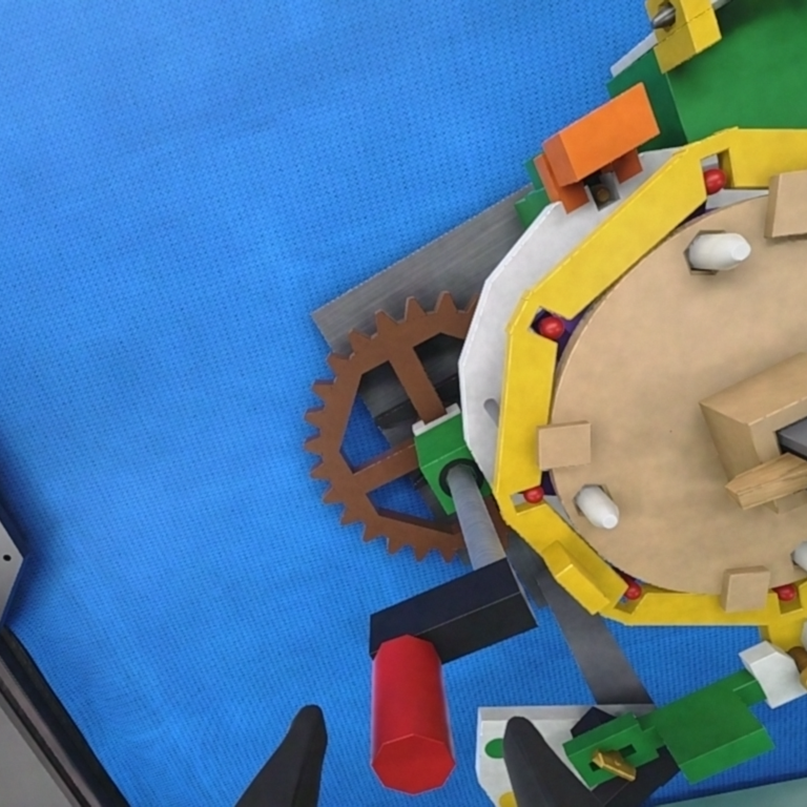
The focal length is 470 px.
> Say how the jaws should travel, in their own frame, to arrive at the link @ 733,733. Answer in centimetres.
right by 10.2, down by 4.3, forward by 3.8
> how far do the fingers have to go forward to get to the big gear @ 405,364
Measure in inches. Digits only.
5.5
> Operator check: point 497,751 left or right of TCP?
right
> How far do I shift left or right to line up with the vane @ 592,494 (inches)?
right by 2.1
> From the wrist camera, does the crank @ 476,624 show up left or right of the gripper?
right
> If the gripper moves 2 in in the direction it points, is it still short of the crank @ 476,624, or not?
no
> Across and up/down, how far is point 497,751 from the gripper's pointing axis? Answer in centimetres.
right by 3.8, down by 8.3
